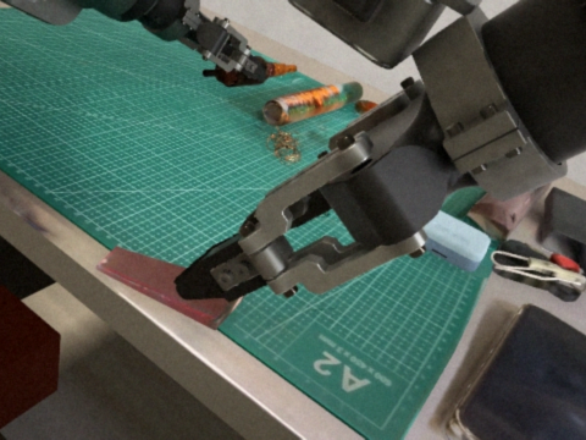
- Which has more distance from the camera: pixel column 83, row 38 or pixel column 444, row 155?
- Pixel column 83, row 38
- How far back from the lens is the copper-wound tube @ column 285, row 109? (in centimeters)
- 52.4 cm
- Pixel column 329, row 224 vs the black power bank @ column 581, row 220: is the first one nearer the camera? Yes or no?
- Yes
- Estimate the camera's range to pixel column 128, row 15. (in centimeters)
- 41.5 cm
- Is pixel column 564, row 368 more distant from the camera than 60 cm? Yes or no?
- No
